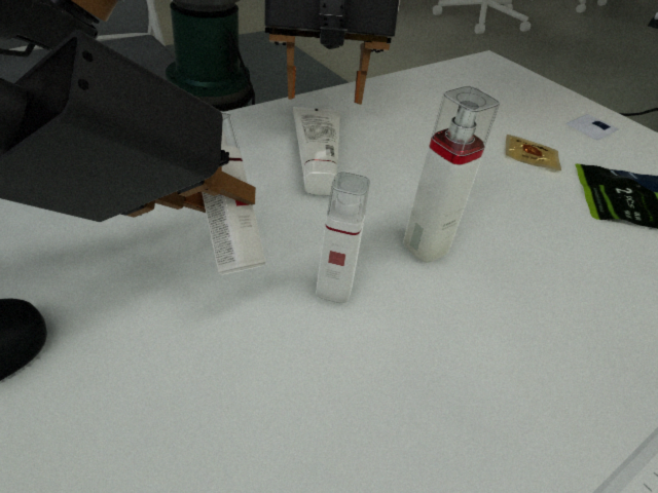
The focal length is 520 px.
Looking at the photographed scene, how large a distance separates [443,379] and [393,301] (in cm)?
8.4

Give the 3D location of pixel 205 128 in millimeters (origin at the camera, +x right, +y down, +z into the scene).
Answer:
(-70, -67, 292)

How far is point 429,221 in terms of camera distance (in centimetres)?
46.7

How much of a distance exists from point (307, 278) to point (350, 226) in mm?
96

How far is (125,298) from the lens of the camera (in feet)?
1.41

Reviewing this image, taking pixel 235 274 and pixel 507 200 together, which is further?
pixel 507 200

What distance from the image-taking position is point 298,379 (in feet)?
1.28

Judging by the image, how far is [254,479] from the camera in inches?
13.06

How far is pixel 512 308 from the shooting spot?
1.529ft

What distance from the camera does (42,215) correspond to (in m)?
0.49

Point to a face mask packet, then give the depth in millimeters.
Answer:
(640, 205), 598 millimeters

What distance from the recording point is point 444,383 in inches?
15.74

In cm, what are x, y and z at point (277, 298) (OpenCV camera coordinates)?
(-4.5, 4.5, 44.7)

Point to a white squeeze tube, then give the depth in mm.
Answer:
[316, 137], 597 mm

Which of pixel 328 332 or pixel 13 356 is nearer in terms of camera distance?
pixel 13 356

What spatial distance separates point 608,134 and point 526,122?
0.12 meters

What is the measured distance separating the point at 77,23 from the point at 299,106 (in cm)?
31.4

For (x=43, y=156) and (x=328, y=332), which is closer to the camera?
(x=43, y=156)

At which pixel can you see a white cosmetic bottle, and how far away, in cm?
[231,236], 37.3 cm

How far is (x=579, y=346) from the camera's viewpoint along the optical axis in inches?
17.36

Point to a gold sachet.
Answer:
(519, 147)
